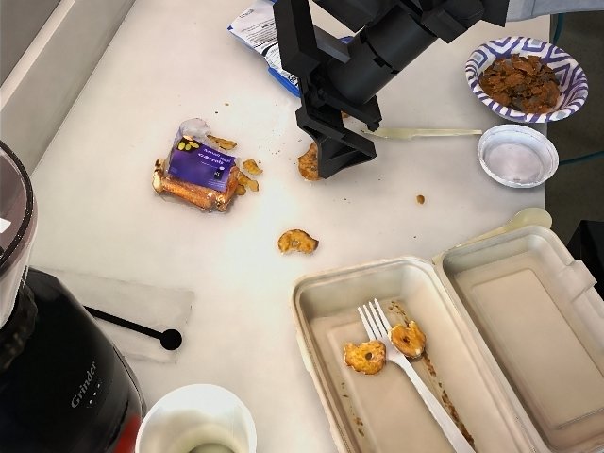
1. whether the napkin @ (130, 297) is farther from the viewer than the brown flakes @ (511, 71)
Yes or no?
No
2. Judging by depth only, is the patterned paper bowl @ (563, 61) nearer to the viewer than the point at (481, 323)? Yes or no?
No
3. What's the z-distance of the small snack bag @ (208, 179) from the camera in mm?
About 716 millimetres
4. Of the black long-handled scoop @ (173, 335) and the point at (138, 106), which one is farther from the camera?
The point at (138, 106)
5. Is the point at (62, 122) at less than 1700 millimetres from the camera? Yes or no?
Yes
